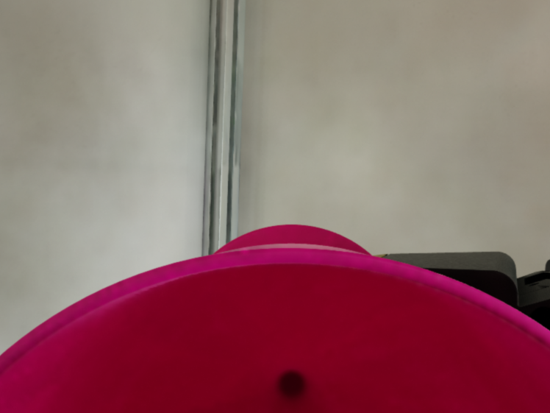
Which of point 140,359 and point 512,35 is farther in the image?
point 512,35

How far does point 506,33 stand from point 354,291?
1.936 ft

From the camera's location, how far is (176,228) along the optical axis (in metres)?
0.857

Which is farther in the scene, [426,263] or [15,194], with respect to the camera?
[15,194]

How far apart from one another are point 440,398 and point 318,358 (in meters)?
0.035

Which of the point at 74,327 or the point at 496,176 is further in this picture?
the point at 496,176

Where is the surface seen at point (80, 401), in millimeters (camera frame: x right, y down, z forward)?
(-32, 32, 122)

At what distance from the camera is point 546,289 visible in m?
0.165

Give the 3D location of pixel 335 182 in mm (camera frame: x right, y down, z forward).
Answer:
(66, -26, 800)

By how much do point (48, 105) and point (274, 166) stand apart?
0.264 metres

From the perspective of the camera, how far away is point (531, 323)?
0.223 feet

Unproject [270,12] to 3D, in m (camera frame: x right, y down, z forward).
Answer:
(-0.005, -0.226, 0.863)

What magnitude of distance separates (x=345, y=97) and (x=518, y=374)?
70.3 centimetres

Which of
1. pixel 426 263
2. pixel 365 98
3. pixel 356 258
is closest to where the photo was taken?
pixel 356 258

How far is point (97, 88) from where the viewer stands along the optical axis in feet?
2.518

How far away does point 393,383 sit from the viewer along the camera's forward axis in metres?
0.155

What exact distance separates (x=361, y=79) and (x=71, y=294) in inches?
14.75

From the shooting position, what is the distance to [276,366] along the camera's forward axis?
0.177 meters

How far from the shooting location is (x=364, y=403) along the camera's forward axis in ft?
0.537

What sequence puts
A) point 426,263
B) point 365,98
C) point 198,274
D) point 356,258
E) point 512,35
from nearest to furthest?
point 356,258 < point 198,274 < point 426,263 < point 512,35 < point 365,98

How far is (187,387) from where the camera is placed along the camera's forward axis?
0.156 m

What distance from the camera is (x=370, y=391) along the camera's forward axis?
0.162m

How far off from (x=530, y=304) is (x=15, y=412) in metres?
0.105
